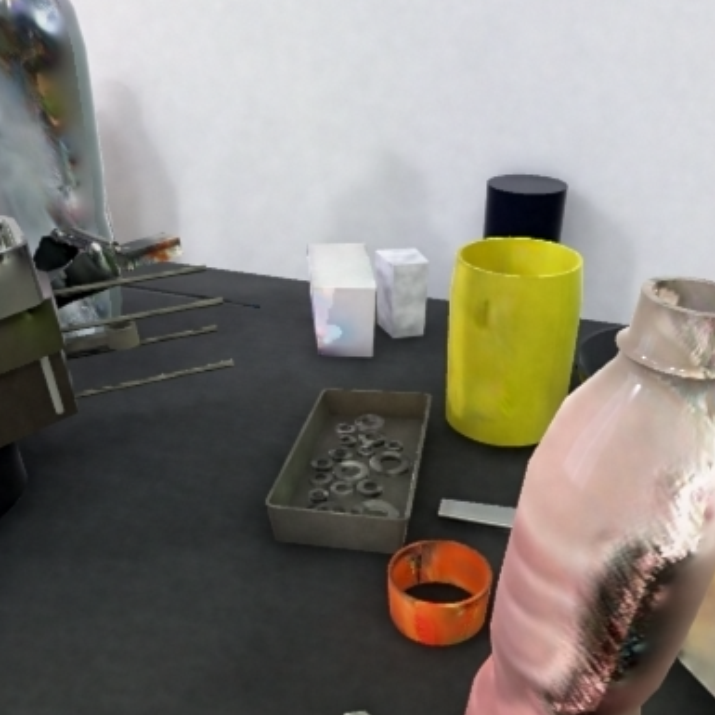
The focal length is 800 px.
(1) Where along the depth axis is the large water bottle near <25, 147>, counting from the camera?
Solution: ~60 cm
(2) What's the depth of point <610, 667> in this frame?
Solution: ~21 cm
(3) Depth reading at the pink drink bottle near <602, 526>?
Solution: ~20 cm
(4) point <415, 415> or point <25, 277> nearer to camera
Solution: point <25, 277>
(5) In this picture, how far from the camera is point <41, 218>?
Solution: ~63 cm
